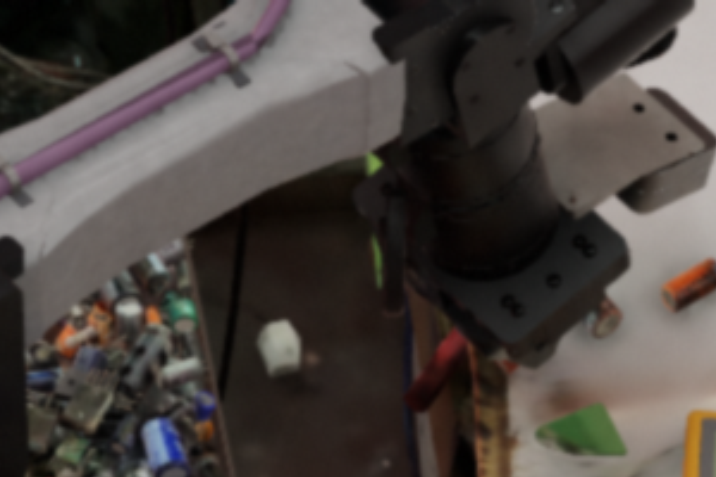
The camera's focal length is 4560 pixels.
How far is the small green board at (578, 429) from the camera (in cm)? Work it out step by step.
Physical span ≈ 3.2 cm
Edges: (537, 429), (615, 429)
Span in pixels = 615 − 537 = 78 px
Depth = focal length × physical span / span in pixels = 4560 × 3.2 / 78 = 187.1 cm
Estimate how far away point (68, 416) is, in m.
1.979
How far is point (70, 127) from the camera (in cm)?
159.4
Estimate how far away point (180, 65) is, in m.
1.615
